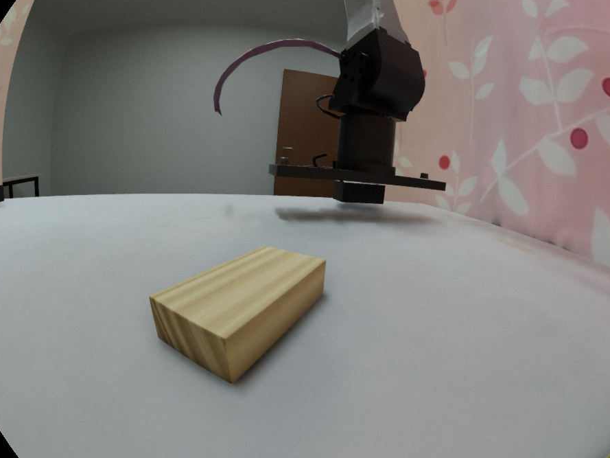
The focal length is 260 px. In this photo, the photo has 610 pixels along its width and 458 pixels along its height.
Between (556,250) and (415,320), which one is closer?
(415,320)

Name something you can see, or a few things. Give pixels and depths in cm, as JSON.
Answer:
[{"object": "striped wooden block", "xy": [264, 290], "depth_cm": 7.4}]

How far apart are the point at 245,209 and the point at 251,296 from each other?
21.7cm

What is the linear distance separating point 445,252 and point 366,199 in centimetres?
18.5

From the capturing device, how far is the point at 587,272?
126mm

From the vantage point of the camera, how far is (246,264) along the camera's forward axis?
0.303ft

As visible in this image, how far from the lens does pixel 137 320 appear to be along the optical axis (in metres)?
0.073

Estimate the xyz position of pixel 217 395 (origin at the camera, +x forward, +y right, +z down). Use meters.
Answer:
(0.050, -0.021, 0.039)

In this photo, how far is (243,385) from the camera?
55mm

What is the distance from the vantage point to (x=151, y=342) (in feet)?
0.209

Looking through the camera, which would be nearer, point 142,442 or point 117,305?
point 142,442

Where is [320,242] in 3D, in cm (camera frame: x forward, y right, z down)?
(17.9, 1.1, 0.9)

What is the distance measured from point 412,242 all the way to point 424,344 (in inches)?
5.23

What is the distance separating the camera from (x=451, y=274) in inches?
5.14

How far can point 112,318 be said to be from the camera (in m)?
0.070

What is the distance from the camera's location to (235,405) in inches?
1.90

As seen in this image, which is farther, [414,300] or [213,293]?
[414,300]

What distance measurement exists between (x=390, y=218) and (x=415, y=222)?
0.097 ft
